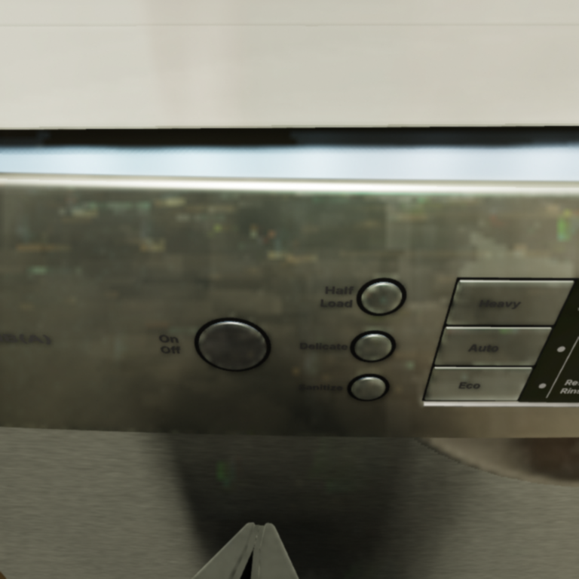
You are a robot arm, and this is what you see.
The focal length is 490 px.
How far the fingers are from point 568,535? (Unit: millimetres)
It measures 198 mm.
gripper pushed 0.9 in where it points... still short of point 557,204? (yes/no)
yes
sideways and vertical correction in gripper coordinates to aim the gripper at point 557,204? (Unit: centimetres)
The in-plane displacement from the gripper axis to point 557,204 amounts to 6.8 cm to the right and 6.0 cm up.
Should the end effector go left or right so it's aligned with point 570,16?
Going by the photo, right.
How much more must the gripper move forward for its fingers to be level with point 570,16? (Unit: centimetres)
Close to 4.7 cm.
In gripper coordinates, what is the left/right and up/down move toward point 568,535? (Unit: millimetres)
The in-plane displacement from the gripper axis to point 568,535 amounts to 138 mm to the right and 115 mm down.
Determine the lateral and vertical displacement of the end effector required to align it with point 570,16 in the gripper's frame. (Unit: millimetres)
You'd move 63 mm to the right and 98 mm up.
